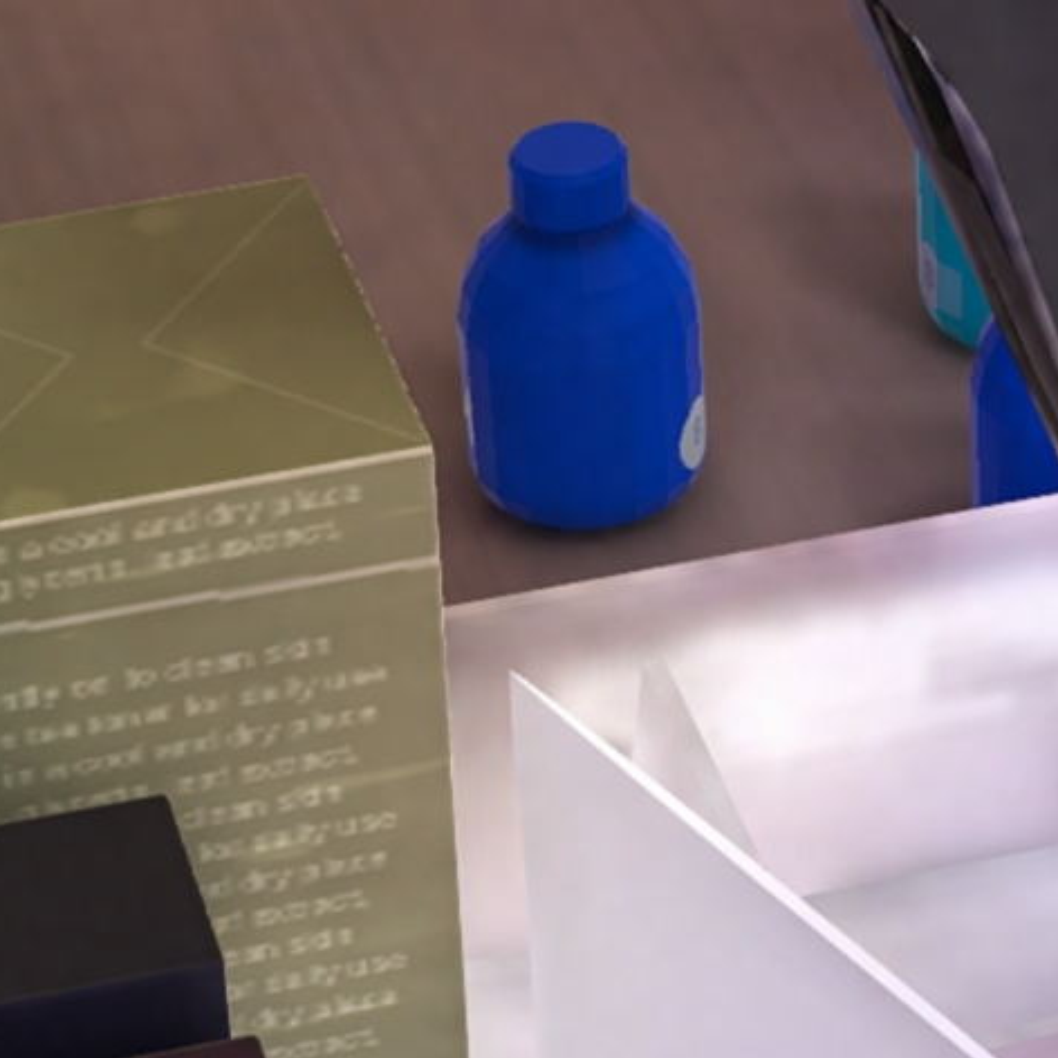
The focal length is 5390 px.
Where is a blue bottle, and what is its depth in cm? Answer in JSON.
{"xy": [588, 350], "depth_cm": 57.7}
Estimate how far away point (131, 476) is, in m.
0.422
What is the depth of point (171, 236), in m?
0.452
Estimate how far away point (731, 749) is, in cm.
51.8
